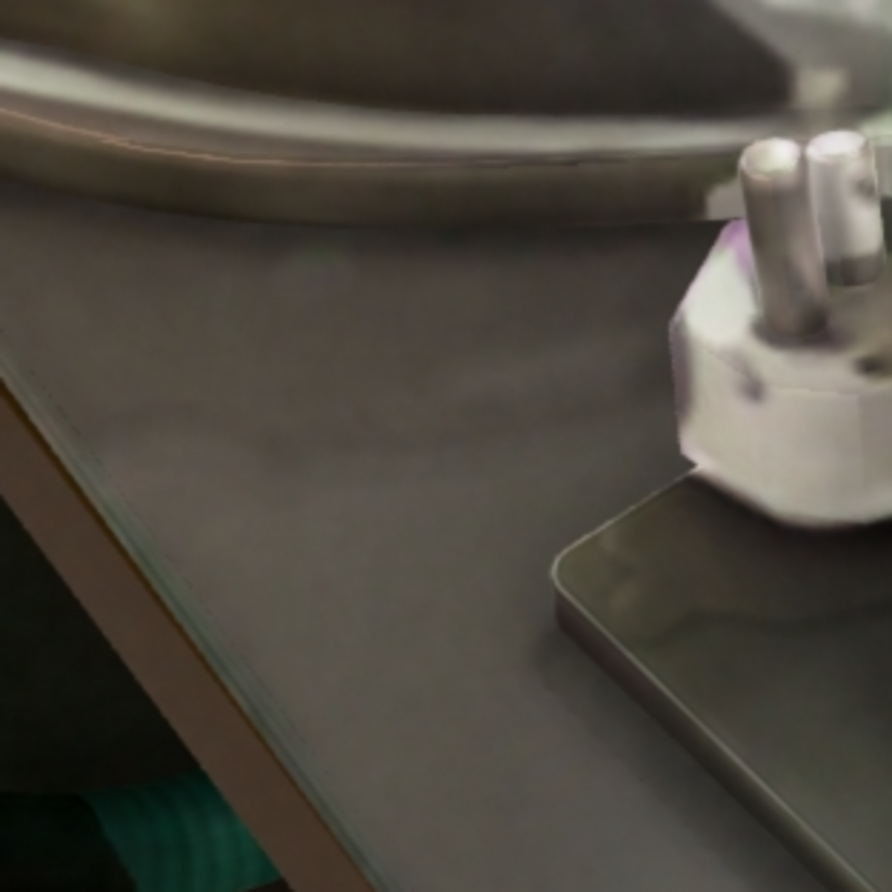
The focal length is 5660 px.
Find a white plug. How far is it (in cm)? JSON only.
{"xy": [816, 344], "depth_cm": 55.9}
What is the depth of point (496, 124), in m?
0.605
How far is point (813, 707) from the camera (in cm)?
55.8
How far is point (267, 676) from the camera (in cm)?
57.2
